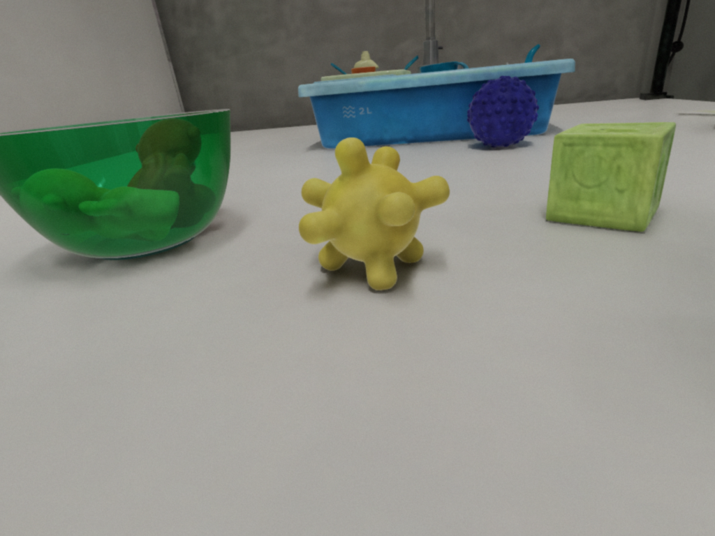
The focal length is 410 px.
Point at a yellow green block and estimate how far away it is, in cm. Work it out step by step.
Pixel: (598, 172)
Endpoints: (551, 165), (665, 177)
Size in the image = sqrt((665 - 551)**2 + (177 - 165)**2) = 115 px
Real size ~ 6.5 cm
Distance from the camera = focal length * real size / size in the image = 410 * 6.5 / 115 = 23.2 cm
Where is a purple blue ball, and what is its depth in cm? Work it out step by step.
Pixel: (503, 121)
Endpoints: (492, 79), (513, 144)
Size in the image = sqrt((513 - 492)**2 + (144 - 79)**2) = 68 px
Real size ~ 8.4 cm
Distance from the camera = focal length * real size / size in the image = 410 * 8.4 / 68 = 50.6 cm
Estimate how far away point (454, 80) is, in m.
0.570
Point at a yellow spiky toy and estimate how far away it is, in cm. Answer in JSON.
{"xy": [360, 207], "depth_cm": 18.5}
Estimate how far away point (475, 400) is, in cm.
12.6
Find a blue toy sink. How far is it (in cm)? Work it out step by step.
Pixel: (378, 82)
Endpoints: (298, 90), (575, 65)
Size in the image = sqrt((575 - 298)**2 + (90 - 65)**2) = 278 px
Real size ~ 38.0 cm
Distance from the camera = focal length * real size / size in the image = 410 * 38.0 / 278 = 56.0 cm
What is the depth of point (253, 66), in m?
1.116
